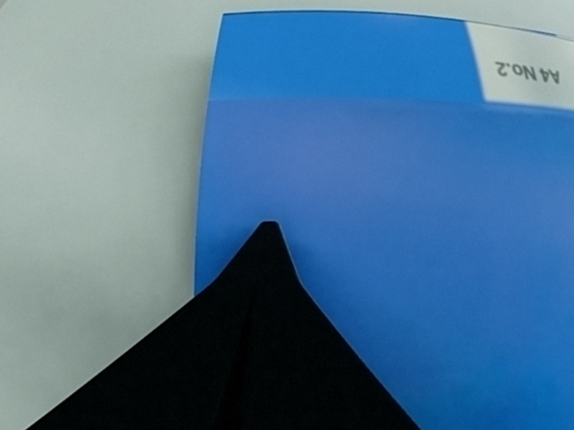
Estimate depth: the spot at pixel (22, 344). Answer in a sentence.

I'd say 11.2 centimeters.

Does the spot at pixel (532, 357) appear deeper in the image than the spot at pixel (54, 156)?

No.

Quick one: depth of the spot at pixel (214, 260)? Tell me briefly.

9.8 centimeters.

